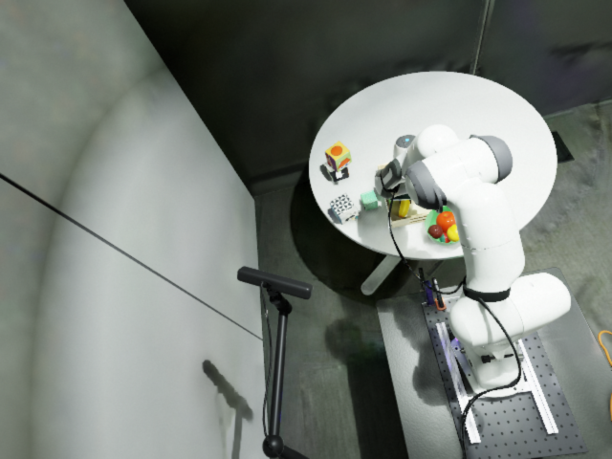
What depth would a depth sensor at the camera report for the patterned block at (345,213)? Tell me briefly.
About 1.44 metres.
So how far away from us is the point at (550,205) in this picture? Tell me briefly.
About 2.09 metres from the camera.
Does the point at (119,231) lie beyond 2 metres of the camera?
Nope.
Find out if the point at (270,115) is farther than 0.9 metres from the camera
Yep.
Tell me if the point at (417,222) is nearer to the camera than 1 metre.
Nope.
Along the viewing direction, how far away is the point at (27,288)? Tell me briefly.
Depth: 0.74 metres.
